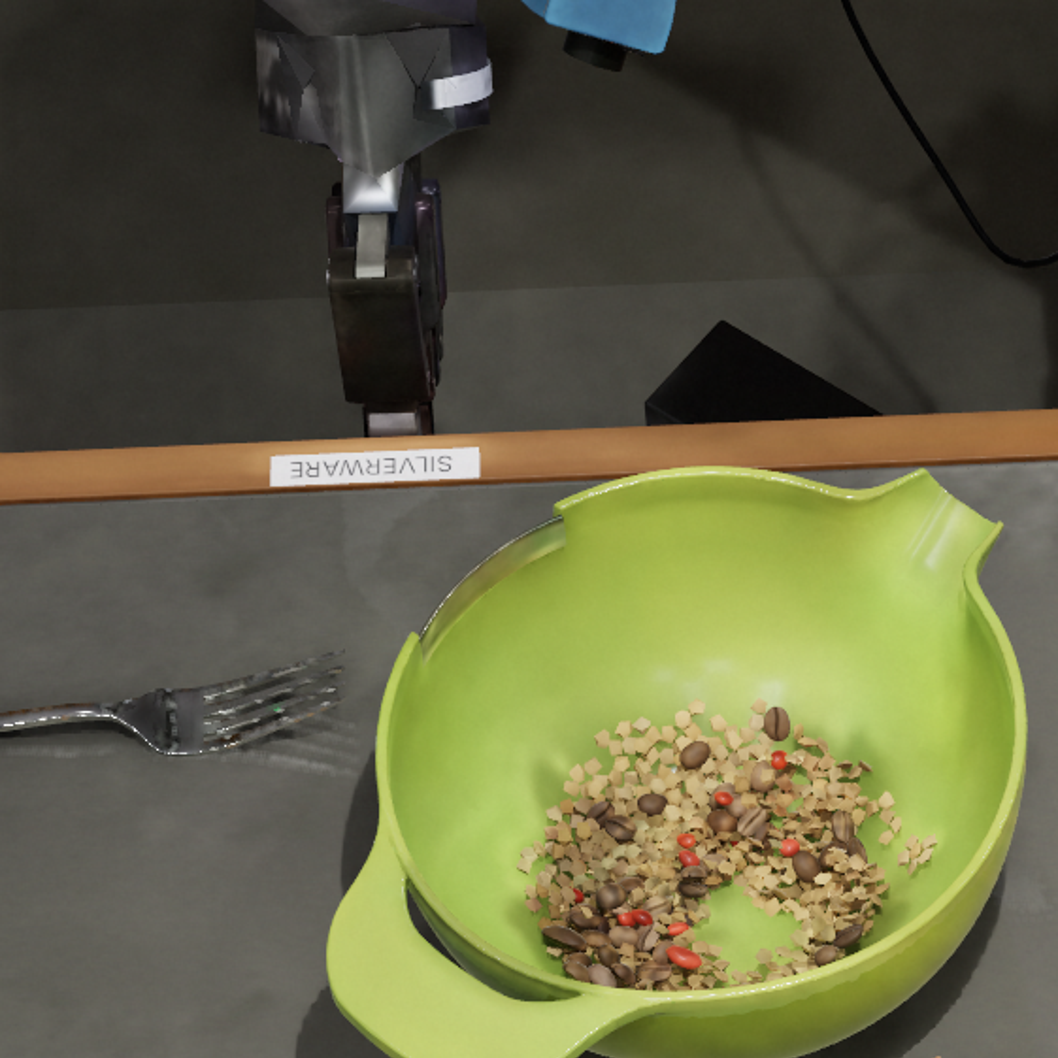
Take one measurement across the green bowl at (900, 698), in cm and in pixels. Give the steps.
Actual size ≈ 19.0 cm
Edges: (379, 806), (1027, 731)
Size in pixels = √((1027 − 379)² + (806 − 731)²) = 652 px
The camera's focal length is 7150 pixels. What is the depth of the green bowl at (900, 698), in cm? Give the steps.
Depth = focal length × actual size / size in pixels = 7150 × 19.0 / 652 = 208.4 cm
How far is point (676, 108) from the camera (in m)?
3.481
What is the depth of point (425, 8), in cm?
227.8
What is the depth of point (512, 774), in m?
2.138
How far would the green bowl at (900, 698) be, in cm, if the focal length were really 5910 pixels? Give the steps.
Depth = focal length × actual size / size in pixels = 5910 × 19.0 / 652 = 172.2 cm
